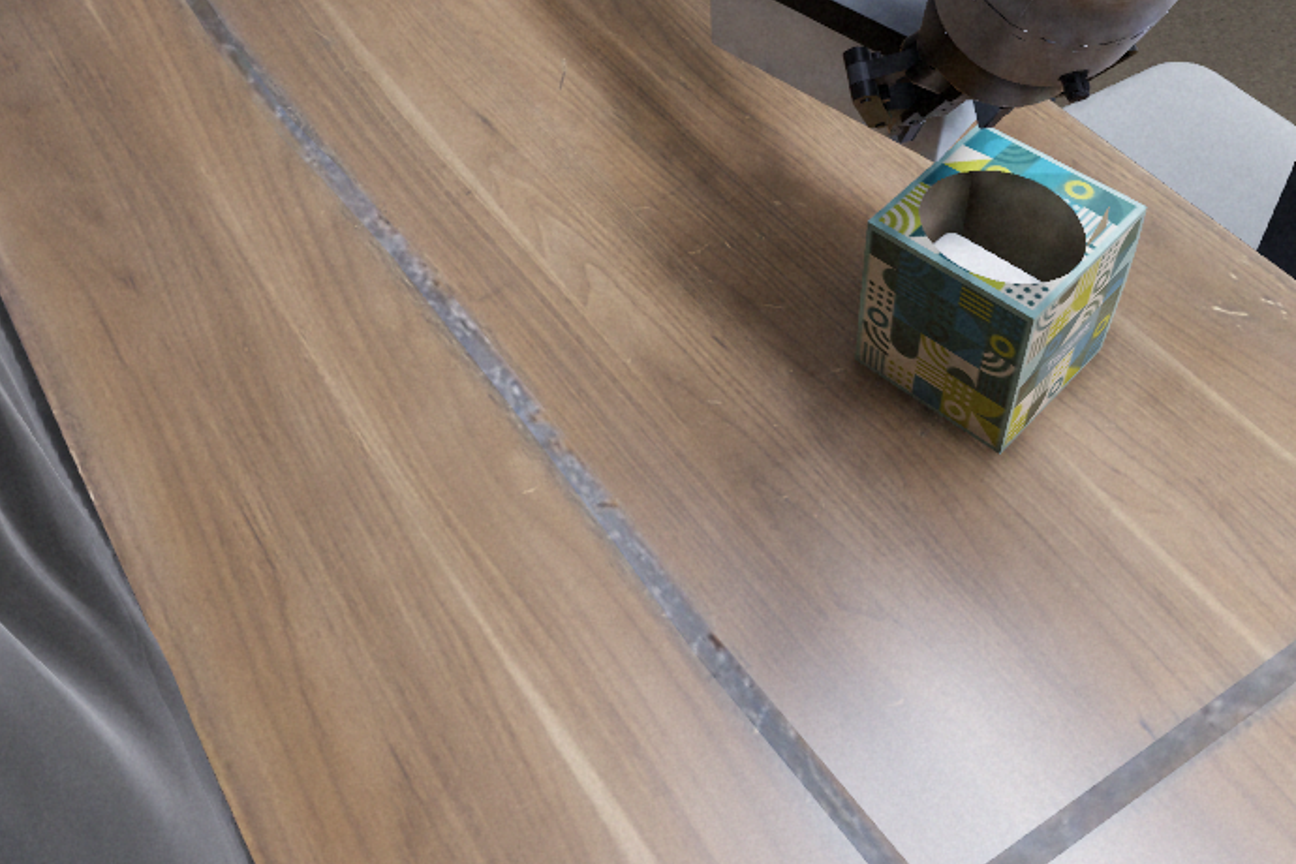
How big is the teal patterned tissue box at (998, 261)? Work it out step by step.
Actual size ≈ 16.7 cm
Edge pixels: (911, 396), (1062, 165)
Apparent size = √((1062 − 911)² + (396 − 165)²) = 276 px
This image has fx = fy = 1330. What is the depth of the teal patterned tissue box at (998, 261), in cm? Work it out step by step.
Distance = focal length × actual size ÷ apparent size = 1330 × 16.7 ÷ 276 = 80.5 cm
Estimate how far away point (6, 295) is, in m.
0.99
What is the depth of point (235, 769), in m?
0.74
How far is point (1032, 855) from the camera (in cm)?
66.8
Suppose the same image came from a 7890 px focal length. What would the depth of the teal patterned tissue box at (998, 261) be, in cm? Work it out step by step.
Distance = focal length × actual size ÷ apparent size = 7890 × 16.7 ÷ 276 = 477.4 cm
